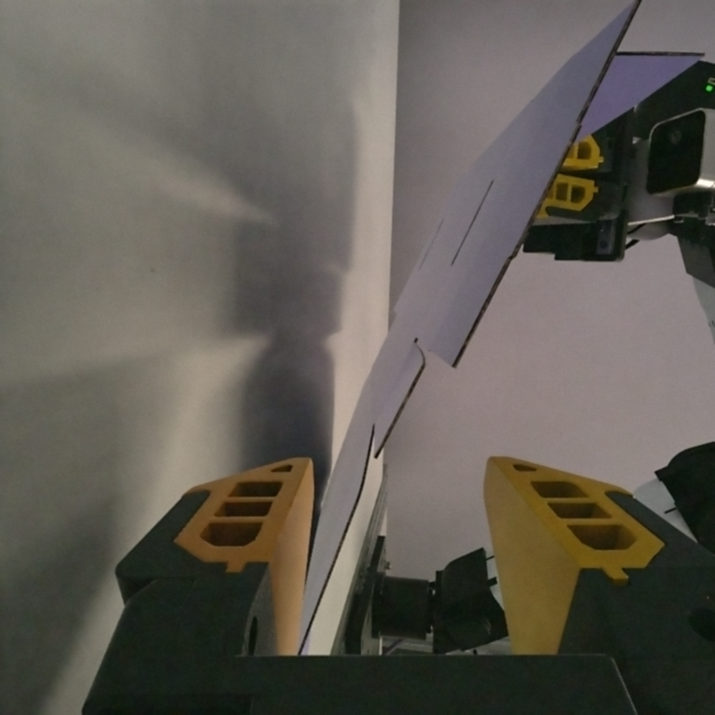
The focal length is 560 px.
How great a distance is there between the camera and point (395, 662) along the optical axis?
0.07m

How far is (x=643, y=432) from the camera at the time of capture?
863 mm

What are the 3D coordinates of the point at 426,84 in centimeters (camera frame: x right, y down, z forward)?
(10.1, -39.9, 82.2)

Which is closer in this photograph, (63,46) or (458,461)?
(63,46)

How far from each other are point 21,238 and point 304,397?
230mm

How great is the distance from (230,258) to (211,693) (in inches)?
6.09

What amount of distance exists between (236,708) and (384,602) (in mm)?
575

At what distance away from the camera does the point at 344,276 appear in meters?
0.43

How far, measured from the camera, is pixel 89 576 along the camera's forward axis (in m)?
0.13

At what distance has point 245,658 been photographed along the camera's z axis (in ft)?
0.25

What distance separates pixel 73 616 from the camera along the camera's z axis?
0.12m

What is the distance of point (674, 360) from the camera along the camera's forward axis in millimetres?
838

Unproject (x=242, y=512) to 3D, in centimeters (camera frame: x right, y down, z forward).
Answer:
(-2.5, 3.4, 12.5)

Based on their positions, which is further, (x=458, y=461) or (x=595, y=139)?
(x=458, y=461)

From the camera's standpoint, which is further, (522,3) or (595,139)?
(522,3)

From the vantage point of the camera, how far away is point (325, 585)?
20.7cm

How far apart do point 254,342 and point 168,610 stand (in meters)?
0.16
